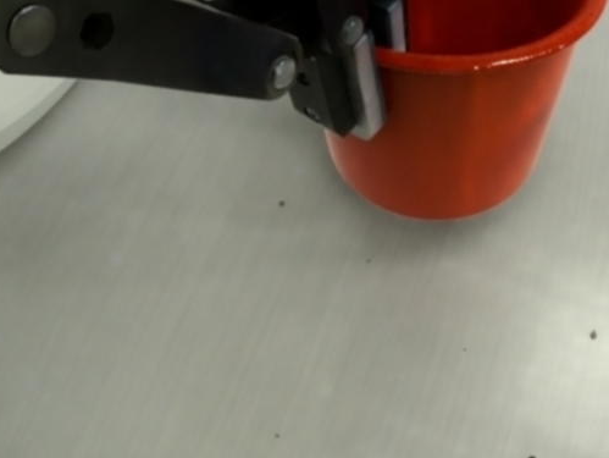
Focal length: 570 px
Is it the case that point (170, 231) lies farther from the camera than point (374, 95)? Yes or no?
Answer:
Yes.
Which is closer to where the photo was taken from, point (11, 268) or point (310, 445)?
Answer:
Point (310, 445).
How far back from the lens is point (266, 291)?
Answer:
~8.6 in.
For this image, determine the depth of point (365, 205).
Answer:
~8.9 in.
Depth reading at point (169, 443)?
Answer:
~7.8 in.
